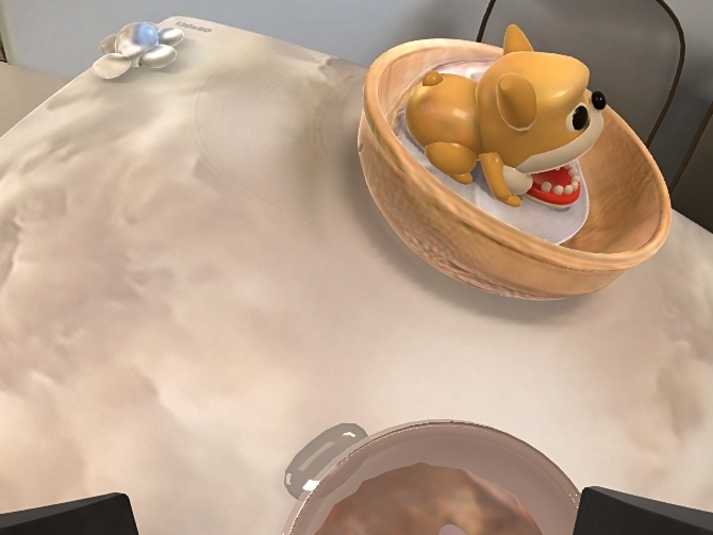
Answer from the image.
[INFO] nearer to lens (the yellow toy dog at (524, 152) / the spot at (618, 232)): The yellow toy dog at (524, 152).
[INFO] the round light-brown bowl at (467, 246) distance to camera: 27.6 cm.
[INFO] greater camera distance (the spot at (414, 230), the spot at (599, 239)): The spot at (599, 239).
